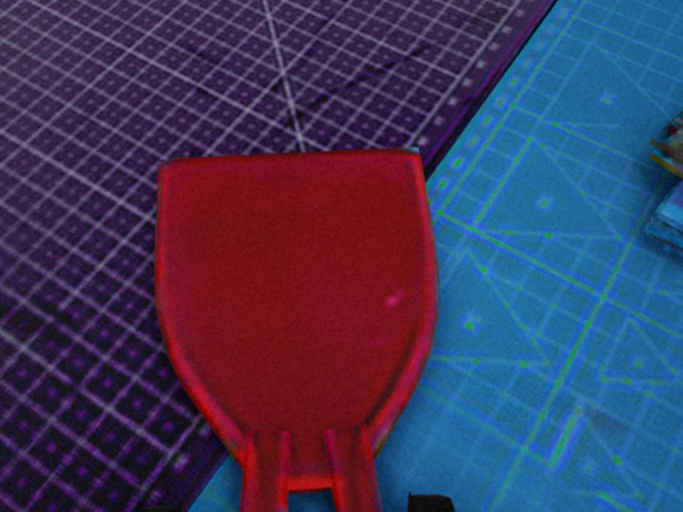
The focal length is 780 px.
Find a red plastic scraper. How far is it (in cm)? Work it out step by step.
Pixel: (273, 370)
Edge pixels: (159, 329), (436, 329)
Apparent size = 436 - 159 = 277 px
Physical size ~ 7.1 cm
Depth = focal length * physical size / apparent size = 780 * 7.1 / 277 = 20.0 cm
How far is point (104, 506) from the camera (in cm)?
18.1
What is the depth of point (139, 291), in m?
0.21
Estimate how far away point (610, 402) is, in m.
0.19
